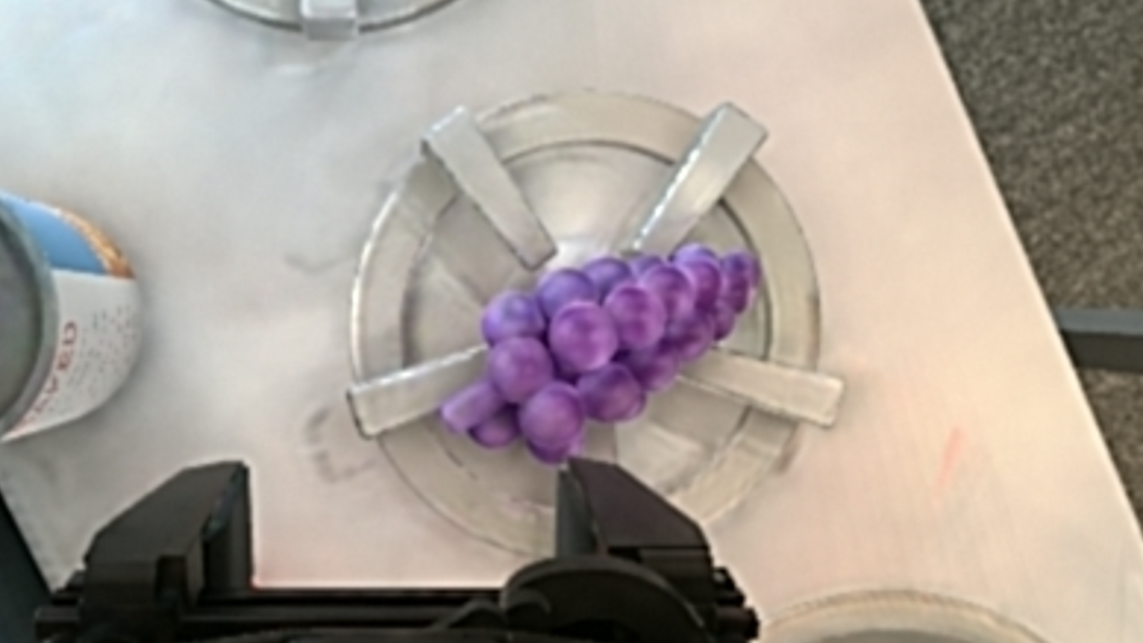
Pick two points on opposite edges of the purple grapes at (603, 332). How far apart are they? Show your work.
Physical size ≈ 9.0 cm
Opposite edges: (448, 431), (736, 249)
Apparent size = √((736 - 448)² + (431 - 249)²) = 341 px
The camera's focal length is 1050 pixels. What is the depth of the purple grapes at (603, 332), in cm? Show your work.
Depth = focal length × physical size / apparent size = 1050 × 9.0 / 341 = 27.7 cm
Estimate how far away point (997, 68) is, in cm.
79.1
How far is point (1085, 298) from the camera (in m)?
0.807
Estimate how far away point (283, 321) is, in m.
0.297
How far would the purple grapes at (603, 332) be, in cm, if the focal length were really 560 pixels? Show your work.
Depth = focal length × physical size / apparent size = 560 × 9.0 / 341 = 14.8 cm
